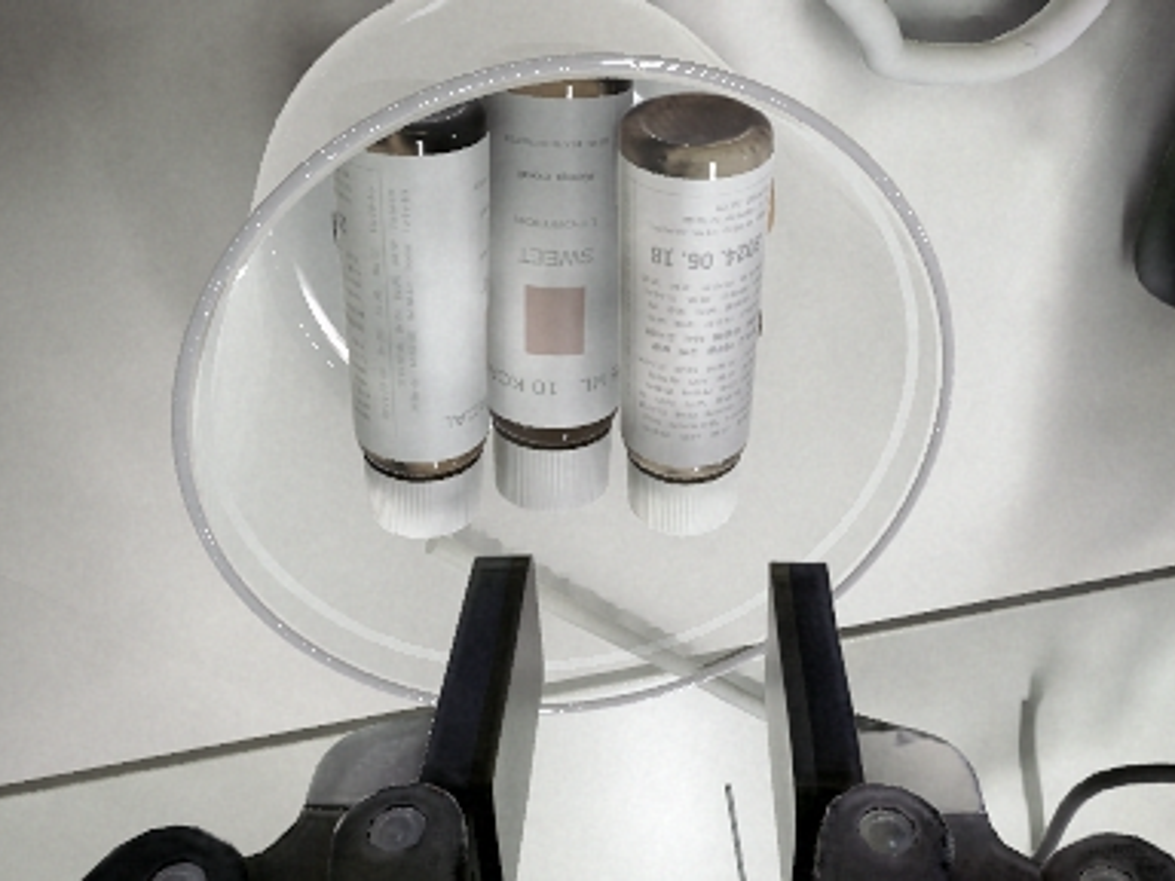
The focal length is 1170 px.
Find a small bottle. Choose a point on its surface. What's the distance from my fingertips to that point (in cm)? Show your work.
Where the fingertips would meet: at (650, 615), depth ≈ 15.0 cm
Small bottle: at (711, 243), depth ≈ 17.6 cm
Forward = object depth − fingertip depth = 17.6 − 15.0 = 2.6 cm
Right of the fingertips ≈ 0.9 cm
Down from the fingertips ≈ -5.2 cm
Straight-line distance = √(forward² + right² + down²) = √(2.6² + 0.9² + (-5.2)²) = 5.9 cm
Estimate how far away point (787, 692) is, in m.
0.123
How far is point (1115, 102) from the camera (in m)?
0.243
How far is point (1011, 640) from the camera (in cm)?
34.2
